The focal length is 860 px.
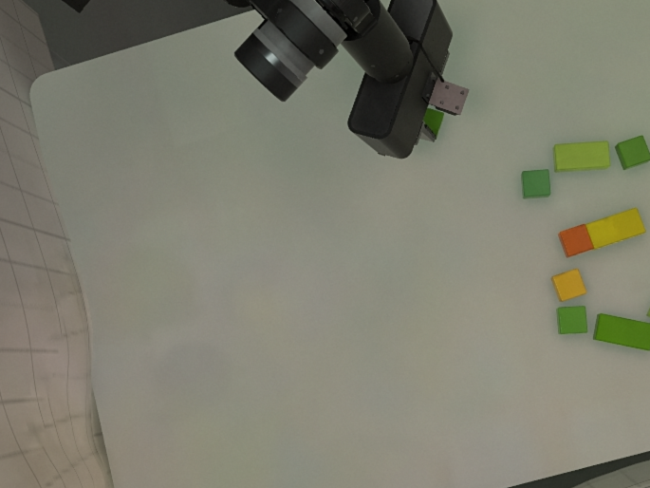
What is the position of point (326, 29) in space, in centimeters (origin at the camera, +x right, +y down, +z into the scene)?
(0.1, -16.4, 66.4)

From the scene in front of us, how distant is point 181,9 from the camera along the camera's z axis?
1.826 metres

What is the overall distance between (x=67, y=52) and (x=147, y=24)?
7.20 inches

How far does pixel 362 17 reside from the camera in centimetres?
67.8

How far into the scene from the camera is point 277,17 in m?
0.662

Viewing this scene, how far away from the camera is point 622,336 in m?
0.915

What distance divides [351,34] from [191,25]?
1.185 m

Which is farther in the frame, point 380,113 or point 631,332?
point 631,332

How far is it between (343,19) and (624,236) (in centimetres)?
42.9

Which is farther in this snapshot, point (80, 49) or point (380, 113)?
point (80, 49)

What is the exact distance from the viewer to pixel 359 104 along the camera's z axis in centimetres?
81.7

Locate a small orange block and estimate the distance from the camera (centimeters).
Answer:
(576, 239), 93.2 centimeters

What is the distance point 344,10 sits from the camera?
66.2 centimetres

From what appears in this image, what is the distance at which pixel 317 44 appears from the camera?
0.664 m

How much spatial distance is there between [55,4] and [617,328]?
1.434 m

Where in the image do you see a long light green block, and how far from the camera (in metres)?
(576,152), 0.943 metres

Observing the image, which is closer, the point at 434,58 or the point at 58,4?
the point at 434,58

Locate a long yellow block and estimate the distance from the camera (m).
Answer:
[606,229], 0.929 m

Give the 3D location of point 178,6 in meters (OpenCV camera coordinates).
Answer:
(-0.309, -0.503, 1.828)

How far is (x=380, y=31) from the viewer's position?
718 mm
